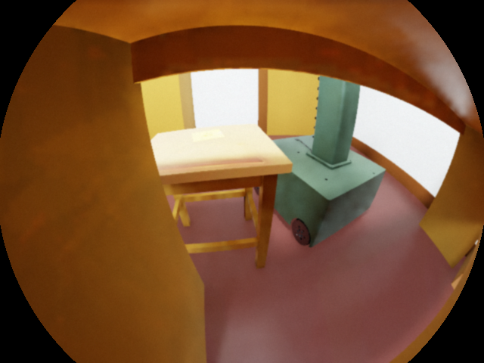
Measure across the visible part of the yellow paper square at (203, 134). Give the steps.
Physical size ≈ 9.7 cm
Endpoints: (192, 137), (221, 132)
Apparent size = √((221 - 192)² + (137 - 132)²) = 29 px
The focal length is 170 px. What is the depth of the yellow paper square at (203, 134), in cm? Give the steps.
Distance = focal length · physical size / apparent size = 170 · 9.7 / 29 = 56.9 cm
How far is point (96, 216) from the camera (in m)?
0.116
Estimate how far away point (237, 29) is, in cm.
16.1
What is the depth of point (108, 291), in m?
0.104
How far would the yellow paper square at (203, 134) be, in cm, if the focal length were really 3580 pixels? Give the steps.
Distance = focal length · physical size / apparent size = 3580 · 9.7 / 29 = 1197.4 cm
